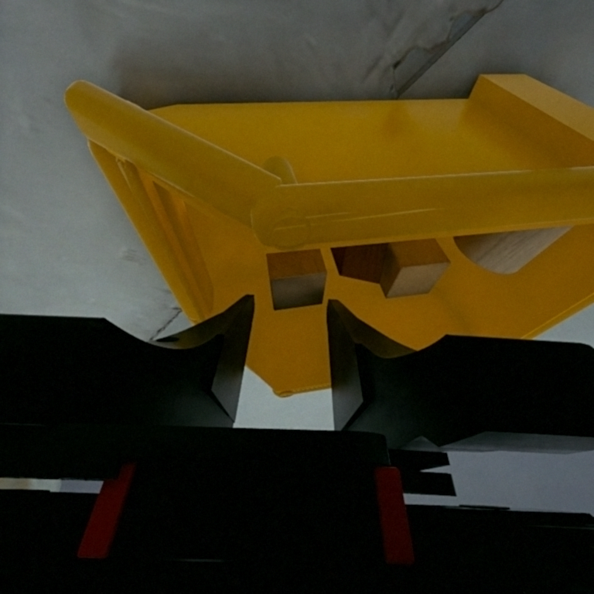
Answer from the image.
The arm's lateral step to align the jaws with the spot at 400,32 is 38 millimetres right.
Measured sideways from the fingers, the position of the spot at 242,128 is 14 millimetres left.
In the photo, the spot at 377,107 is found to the right of the gripper.
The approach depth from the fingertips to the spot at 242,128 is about 9 millimetres.
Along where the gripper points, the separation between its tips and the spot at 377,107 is 34 millimetres.
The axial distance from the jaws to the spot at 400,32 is 42 millimetres.
